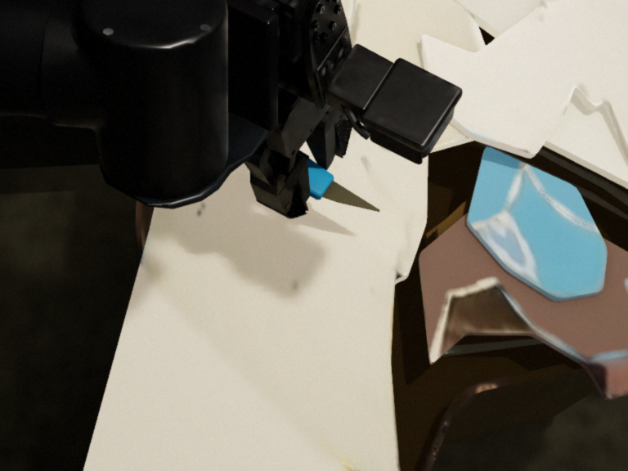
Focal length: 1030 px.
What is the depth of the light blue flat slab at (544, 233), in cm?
90.6
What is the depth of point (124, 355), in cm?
86.1
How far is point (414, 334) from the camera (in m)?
0.980
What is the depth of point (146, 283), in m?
0.883
